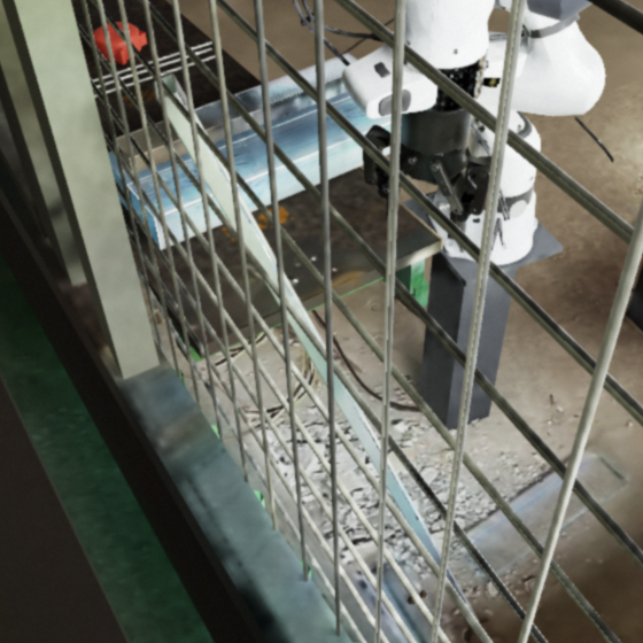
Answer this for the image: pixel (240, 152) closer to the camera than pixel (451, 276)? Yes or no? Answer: yes
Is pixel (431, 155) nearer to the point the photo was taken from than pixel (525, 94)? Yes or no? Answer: yes
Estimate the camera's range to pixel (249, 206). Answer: 1.13 meters or so.
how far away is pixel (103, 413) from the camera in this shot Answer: Maybe 1.58 meters.
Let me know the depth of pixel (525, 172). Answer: Depth: 1.49 meters.
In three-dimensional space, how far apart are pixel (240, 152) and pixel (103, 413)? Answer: 0.63 meters
